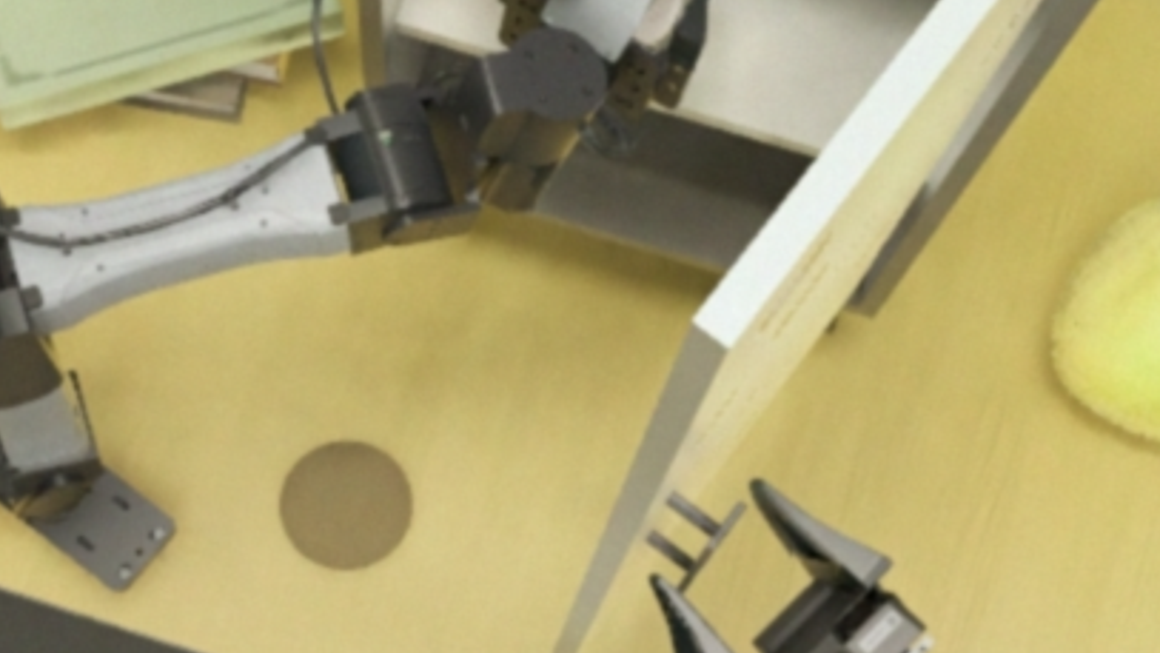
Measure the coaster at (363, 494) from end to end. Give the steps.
True span ~ 10.3 cm
Edges: (279, 506), (413, 506)
Span in the image = 413 - 279 = 134 px
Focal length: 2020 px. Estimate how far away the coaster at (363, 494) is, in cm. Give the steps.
Distance from the camera = focal length * true span / span in the image = 2020 * 10.3 / 134 = 155.3 cm
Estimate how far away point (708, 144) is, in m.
1.529
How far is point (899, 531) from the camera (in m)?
1.609
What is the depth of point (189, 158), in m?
1.625
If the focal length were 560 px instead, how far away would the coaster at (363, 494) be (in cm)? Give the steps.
Distance from the camera = focal length * true span / span in the image = 560 * 10.3 / 134 = 43.0 cm
